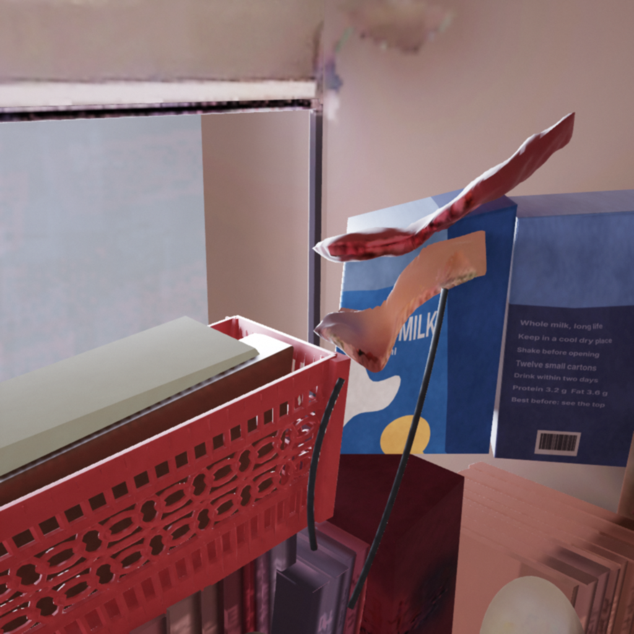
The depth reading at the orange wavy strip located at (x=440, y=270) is 34 centimeters.
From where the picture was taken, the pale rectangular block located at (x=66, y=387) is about 30 centimeters away.
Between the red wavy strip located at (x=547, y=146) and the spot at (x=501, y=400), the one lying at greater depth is the spot at (x=501, y=400).
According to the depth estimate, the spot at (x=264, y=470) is 31 centimeters from the camera.
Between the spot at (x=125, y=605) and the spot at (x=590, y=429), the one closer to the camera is the spot at (x=125, y=605).
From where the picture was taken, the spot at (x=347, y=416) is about 40 centimeters away.
